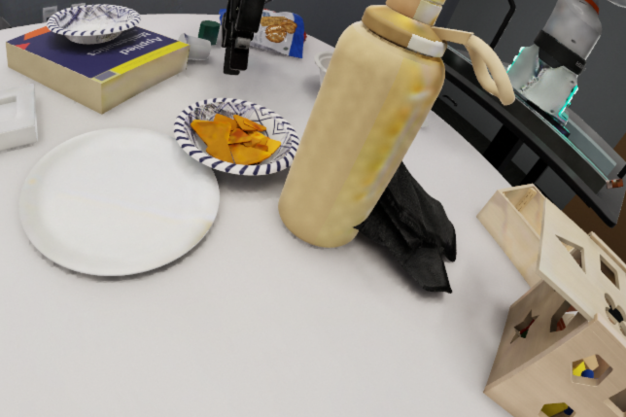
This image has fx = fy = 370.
> I'm curious how wide the tan water bottle at (330, 153) is. (Unit: centimetres)
8.5 cm
> From this vantage point, how far off is the patterned bowl at (95, 18) in centimetres?
47.5 cm
> Checking: how far is the tan water bottle at (330, 153) from the black cloth at (392, 226) in centimetres?
11.8 cm
